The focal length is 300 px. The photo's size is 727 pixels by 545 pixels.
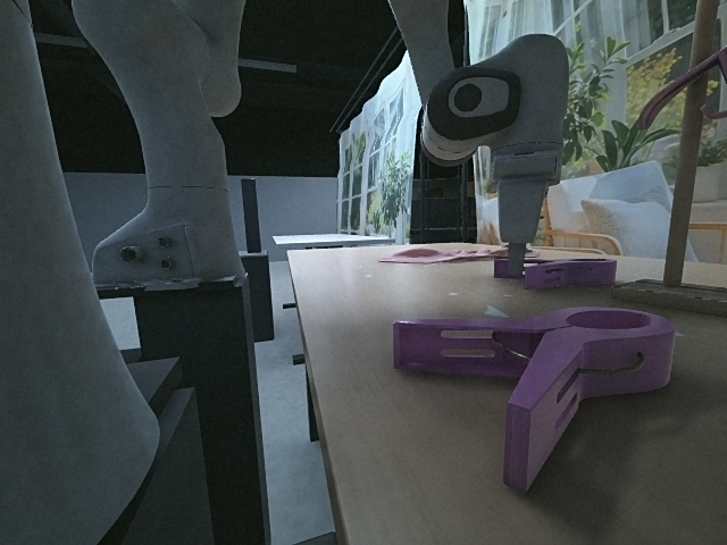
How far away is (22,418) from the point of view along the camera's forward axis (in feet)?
0.22

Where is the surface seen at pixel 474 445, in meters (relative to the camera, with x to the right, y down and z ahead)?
(0.042, 0.065, 0.114)

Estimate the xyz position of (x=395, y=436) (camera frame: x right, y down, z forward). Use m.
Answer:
(0.013, 0.065, 0.120)

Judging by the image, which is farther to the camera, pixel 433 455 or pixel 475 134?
pixel 475 134

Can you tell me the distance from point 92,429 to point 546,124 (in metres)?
0.47

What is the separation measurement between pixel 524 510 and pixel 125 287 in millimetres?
480

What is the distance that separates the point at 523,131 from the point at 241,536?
75.5cm

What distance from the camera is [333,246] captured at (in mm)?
1797

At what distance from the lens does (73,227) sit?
97 millimetres

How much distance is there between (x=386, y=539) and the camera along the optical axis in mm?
81

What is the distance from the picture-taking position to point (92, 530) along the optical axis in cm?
7.6

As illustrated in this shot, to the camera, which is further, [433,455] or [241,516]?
[241,516]

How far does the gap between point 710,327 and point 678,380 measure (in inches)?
4.89

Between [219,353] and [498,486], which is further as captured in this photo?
[219,353]

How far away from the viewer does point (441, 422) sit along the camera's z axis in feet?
0.42

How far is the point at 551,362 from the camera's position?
116 millimetres

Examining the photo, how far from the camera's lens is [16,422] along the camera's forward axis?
6.7 cm
